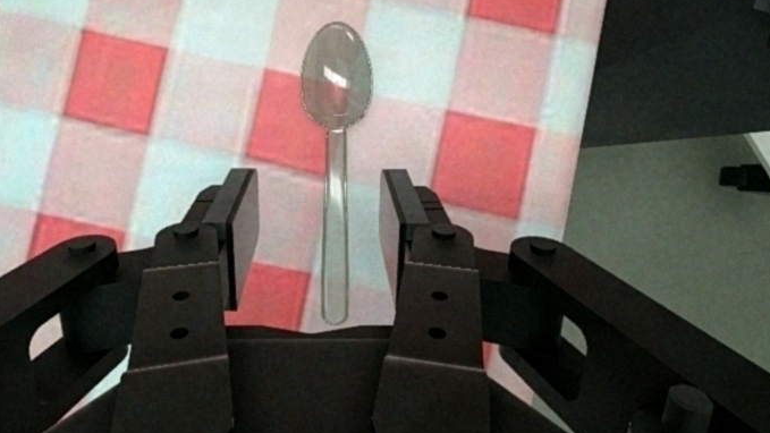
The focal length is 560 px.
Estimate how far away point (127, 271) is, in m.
0.107
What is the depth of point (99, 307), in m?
0.104
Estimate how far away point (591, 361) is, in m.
0.090
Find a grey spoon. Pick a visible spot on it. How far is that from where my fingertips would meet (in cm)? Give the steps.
Where the fingertips would meet: at (318, 209), depth ~ 15.3 cm
Grey spoon: at (343, 47), depth ~ 23.8 cm
Forward = object depth - fingertip depth = 23.8 - 15.3 = 8.5 cm
Right of the fingertips ~ 0.7 cm
Down from the fingertips ~ -5.9 cm
Straight-line distance = sqrt(forward**2 + right**2 + down**2) = sqrt(8.5**2 + 0.7**2 + (-5.9)**2) = 10.4 cm
